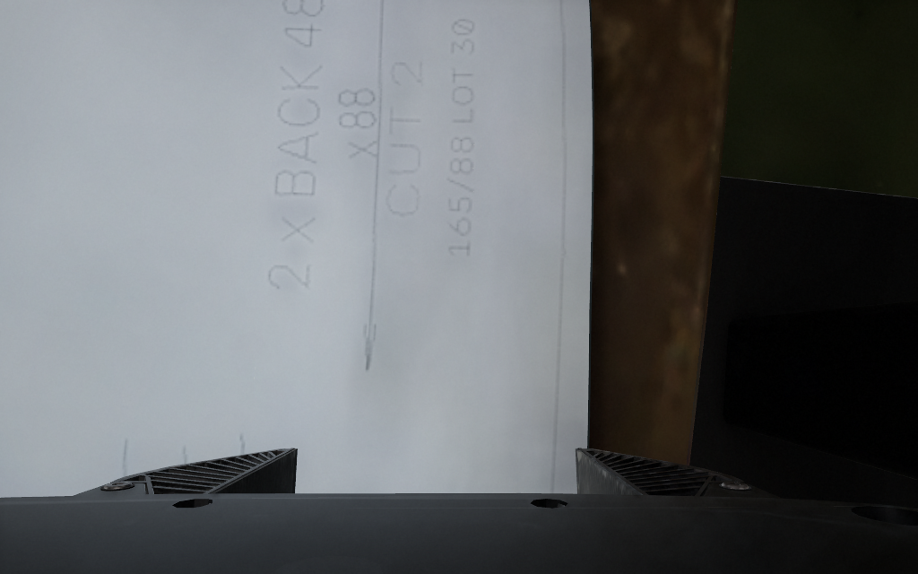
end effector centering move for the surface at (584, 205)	55 millimeters to the right, 96 millimeters up
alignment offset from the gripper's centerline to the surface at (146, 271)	117 millimeters to the left, 71 millimeters up
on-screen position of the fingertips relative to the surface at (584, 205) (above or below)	below
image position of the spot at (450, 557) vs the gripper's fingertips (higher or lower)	lower
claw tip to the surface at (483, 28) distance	178 millimeters
